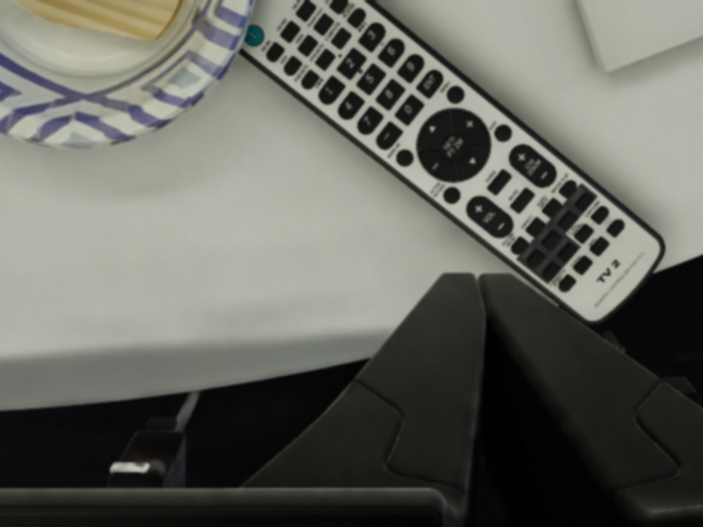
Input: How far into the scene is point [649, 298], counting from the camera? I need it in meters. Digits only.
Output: 1.180
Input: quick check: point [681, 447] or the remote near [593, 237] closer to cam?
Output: point [681, 447]
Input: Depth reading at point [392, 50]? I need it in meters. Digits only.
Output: 0.363
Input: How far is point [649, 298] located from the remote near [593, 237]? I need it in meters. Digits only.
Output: 0.852
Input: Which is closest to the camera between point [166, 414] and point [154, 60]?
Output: point [154, 60]
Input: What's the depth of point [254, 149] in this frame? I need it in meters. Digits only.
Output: 0.400
